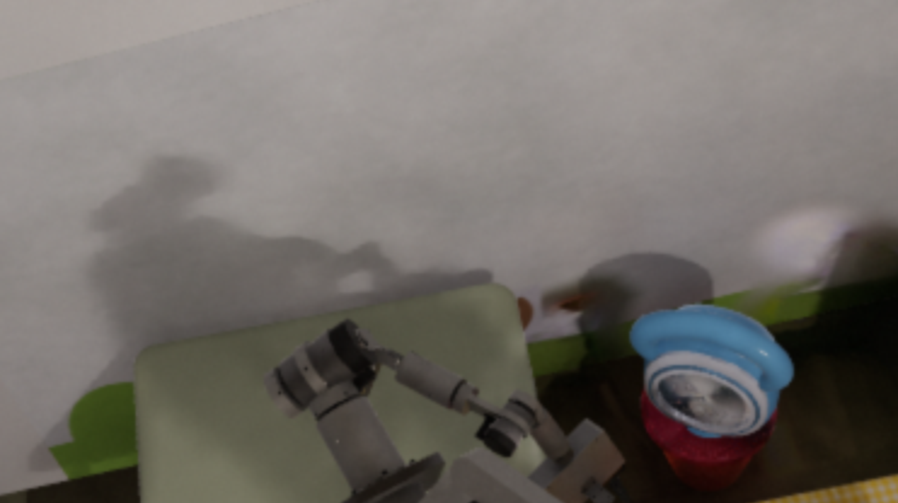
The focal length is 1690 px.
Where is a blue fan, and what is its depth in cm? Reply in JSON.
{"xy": [732, 392], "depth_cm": 306.3}
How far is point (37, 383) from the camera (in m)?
3.406
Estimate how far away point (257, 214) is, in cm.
303.4
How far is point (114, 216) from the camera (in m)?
2.987
